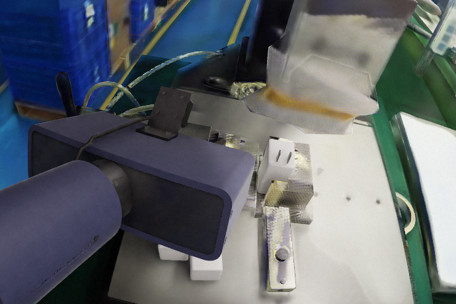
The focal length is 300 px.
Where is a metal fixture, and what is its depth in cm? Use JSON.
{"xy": [291, 194], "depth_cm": 35.6}
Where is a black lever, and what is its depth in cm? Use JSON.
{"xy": [60, 79], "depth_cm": 31.3}
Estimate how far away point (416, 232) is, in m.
0.52
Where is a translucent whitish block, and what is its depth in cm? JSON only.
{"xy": [334, 40], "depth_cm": 22.1}
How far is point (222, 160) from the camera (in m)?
0.20
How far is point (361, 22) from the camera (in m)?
0.21
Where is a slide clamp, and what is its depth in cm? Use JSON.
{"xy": [280, 271], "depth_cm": 31.6}
